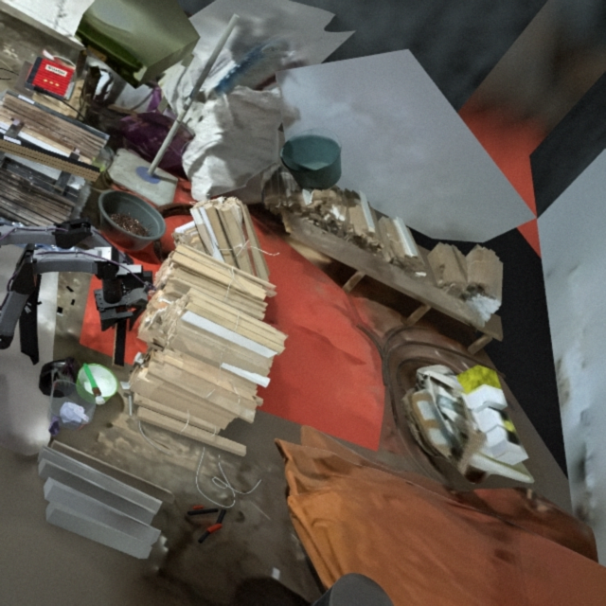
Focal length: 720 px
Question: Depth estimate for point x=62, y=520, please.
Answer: I'd estimate 206 cm.

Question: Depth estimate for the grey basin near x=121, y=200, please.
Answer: I'd estimate 327 cm.

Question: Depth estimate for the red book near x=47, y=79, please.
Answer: I'd estimate 337 cm.

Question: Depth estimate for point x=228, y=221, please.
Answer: I'd estimate 316 cm.

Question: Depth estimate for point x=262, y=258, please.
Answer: I'd estimate 340 cm.

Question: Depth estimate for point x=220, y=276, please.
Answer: I'd estimate 284 cm.

